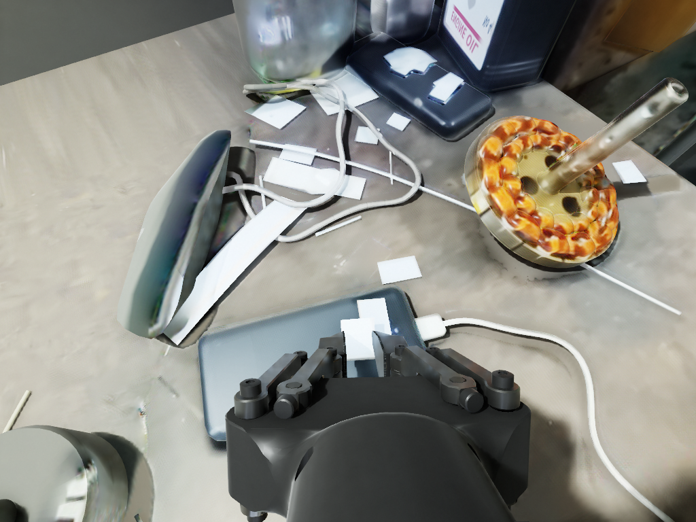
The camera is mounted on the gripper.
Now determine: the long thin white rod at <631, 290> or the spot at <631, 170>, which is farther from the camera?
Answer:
the spot at <631, 170>
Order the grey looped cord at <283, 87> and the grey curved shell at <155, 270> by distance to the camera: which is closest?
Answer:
the grey curved shell
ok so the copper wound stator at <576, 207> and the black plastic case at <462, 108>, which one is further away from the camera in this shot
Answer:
the black plastic case
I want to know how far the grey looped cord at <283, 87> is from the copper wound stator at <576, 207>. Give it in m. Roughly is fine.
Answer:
roughly 0.28 m
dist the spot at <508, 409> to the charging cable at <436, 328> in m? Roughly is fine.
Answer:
roughly 0.14 m
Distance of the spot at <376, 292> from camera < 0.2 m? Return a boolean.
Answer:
false
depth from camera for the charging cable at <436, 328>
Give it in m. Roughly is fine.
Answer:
roughly 0.25 m
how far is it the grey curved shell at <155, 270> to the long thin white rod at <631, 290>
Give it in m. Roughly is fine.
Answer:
roughly 0.33 m
